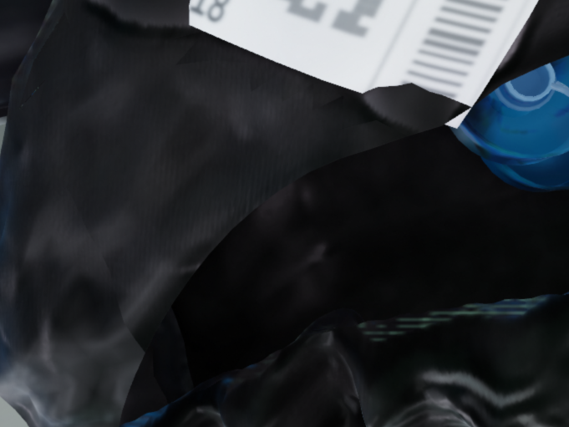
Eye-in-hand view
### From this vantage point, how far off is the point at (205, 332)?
31.0 cm.

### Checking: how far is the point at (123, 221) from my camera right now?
20.7 cm.

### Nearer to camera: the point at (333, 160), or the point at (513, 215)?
The point at (333, 160).

